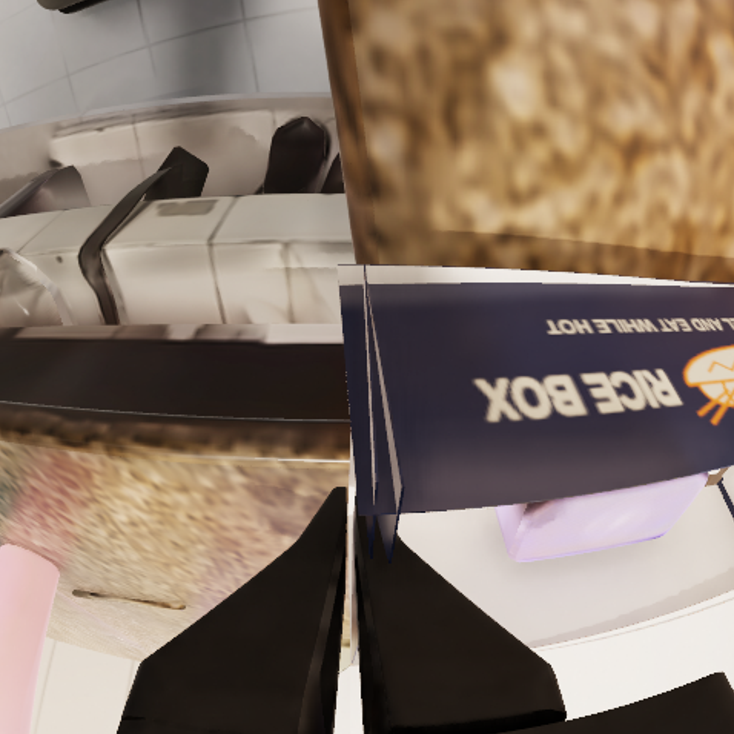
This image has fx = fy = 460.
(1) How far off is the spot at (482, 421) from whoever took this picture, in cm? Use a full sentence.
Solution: The camera sees the spot at (482, 421) at a depth of 7 cm.
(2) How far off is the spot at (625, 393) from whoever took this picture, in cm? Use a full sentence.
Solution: The camera sees the spot at (625, 393) at a depth of 7 cm.
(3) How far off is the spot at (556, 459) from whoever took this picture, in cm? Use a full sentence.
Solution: The camera sees the spot at (556, 459) at a depth of 7 cm.
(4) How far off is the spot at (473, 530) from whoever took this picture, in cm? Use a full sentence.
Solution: The camera sees the spot at (473, 530) at a depth of 17 cm.
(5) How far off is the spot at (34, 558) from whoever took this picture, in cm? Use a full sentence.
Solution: The camera sees the spot at (34, 558) at a depth of 29 cm.
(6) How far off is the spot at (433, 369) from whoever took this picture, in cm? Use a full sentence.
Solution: The camera sees the spot at (433, 369) at a depth of 8 cm.
